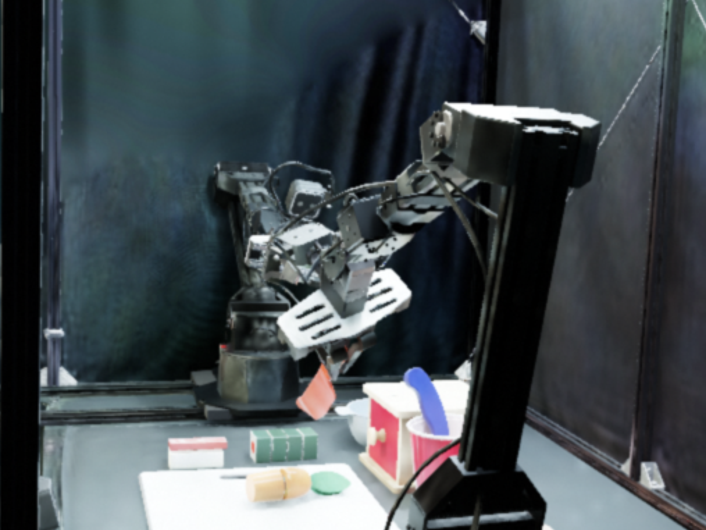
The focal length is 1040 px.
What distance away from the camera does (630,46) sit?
4.684ft

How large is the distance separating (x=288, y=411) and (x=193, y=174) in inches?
18.65

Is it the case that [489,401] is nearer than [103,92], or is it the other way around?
[489,401]

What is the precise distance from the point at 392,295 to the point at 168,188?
771mm

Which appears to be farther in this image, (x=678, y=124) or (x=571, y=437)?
(x=571, y=437)

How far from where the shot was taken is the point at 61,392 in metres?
1.752

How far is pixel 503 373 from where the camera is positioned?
0.737 metres

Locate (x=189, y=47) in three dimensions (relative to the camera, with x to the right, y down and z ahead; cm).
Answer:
(-27.3, -36.3, 175.3)

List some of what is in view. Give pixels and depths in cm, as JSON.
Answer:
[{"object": "orange carrot", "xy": [298, 484], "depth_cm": 126.6}, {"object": "green sushi roll", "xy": [263, 448], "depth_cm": 143.4}, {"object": "striped toy", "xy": [174, 445], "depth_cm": 139.9}, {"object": "red knife", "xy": [317, 401], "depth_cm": 126.6}]

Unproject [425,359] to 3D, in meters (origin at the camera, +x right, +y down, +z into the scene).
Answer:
(0.135, 0.175, 1.932)

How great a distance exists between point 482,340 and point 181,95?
1.143 metres

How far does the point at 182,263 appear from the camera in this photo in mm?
1812

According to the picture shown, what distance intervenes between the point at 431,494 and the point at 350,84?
116.7cm

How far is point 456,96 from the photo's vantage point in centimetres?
187.7

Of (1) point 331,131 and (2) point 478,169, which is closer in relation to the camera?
(2) point 478,169

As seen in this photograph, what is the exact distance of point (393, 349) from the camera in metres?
1.909

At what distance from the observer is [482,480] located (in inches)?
29.87

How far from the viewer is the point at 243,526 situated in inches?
46.74
